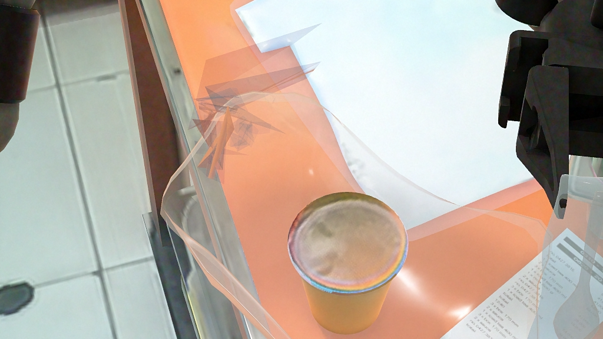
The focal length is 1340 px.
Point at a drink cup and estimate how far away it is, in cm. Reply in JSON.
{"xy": [350, 273], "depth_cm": 101.0}
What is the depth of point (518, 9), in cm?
81.9
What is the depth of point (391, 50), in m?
1.239
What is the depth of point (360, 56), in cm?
124.2
